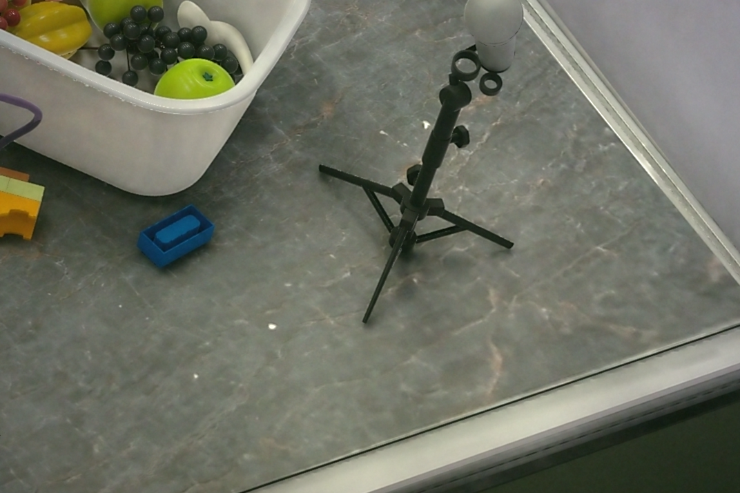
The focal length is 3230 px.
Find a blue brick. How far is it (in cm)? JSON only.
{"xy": [162, 244], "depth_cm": 287.7}
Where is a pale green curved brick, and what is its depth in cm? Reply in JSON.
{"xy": [27, 188], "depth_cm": 286.6}
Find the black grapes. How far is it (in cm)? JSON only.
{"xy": [148, 41], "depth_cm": 299.3}
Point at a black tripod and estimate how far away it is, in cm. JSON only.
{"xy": [441, 137], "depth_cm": 286.3}
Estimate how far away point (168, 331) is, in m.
2.838
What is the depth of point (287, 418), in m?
2.806
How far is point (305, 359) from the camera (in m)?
2.858
